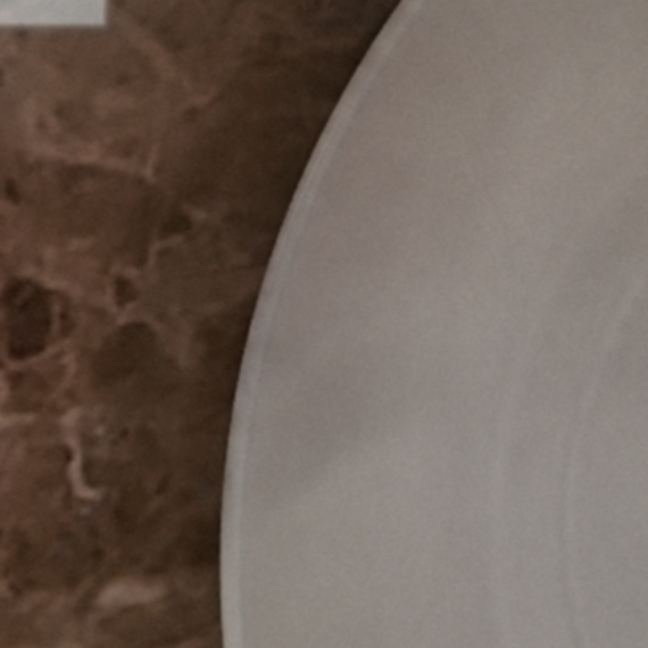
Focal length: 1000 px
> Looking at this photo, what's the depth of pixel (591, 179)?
about 0.16 metres
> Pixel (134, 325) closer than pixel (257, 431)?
no
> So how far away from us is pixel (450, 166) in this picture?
about 0.14 metres
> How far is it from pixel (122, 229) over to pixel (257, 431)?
about 0.05 metres
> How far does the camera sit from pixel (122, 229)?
about 0.17 metres
